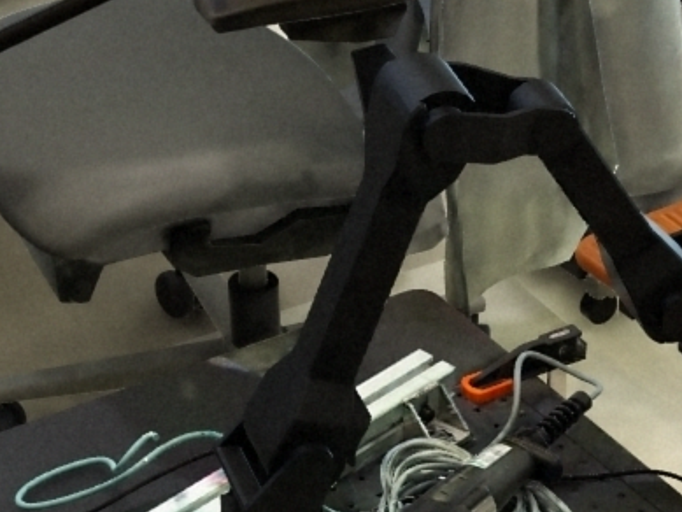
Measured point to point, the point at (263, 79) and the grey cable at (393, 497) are 1.06 m apart.
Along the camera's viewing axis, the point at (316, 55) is 3.60 m out.
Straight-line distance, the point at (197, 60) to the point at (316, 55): 0.36 m.
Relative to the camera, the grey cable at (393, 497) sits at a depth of 2.25 m.
